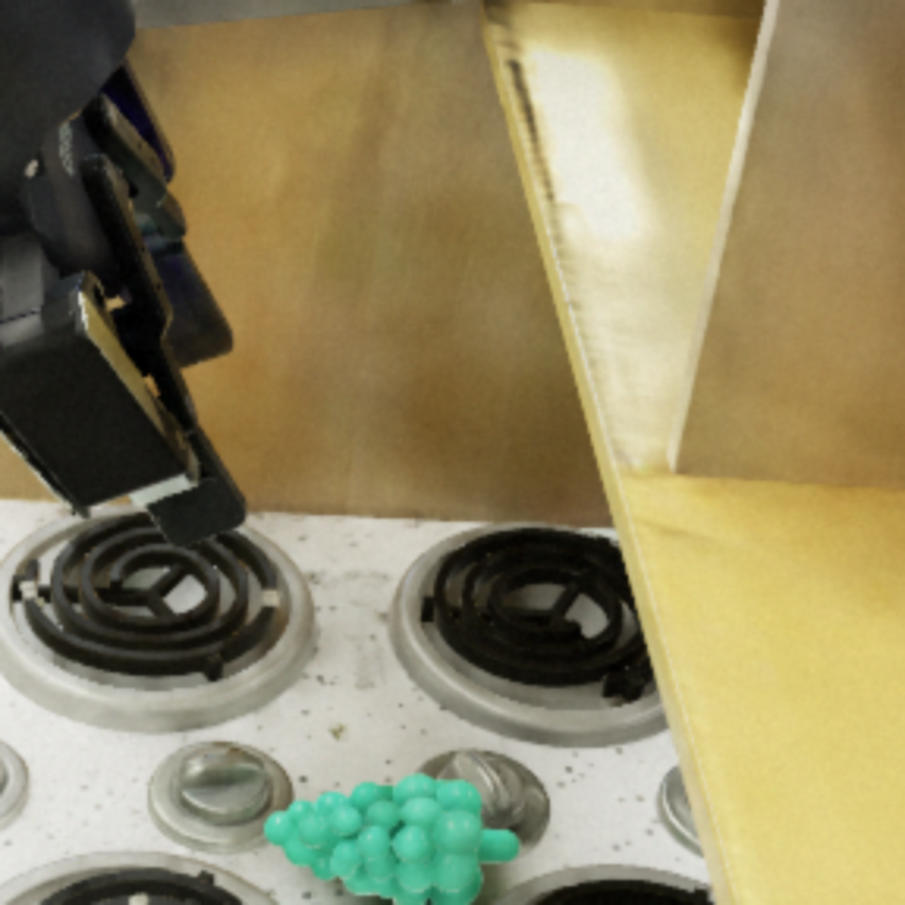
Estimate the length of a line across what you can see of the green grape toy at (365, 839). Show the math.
True span: about 8.6 cm
Edge pixels: (267, 839), (518, 839)
Span in the image = 518 - 267 = 251 px
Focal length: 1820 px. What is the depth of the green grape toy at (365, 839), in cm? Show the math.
Depth = focal length * true span / span in the image = 1820 * 8.6 / 251 = 62.4 cm
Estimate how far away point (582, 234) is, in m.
0.528
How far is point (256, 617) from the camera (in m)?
0.722
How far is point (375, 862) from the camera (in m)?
0.614
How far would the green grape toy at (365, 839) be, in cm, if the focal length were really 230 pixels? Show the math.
Depth = focal length * true span / span in the image = 230 * 8.6 / 251 = 7.9 cm
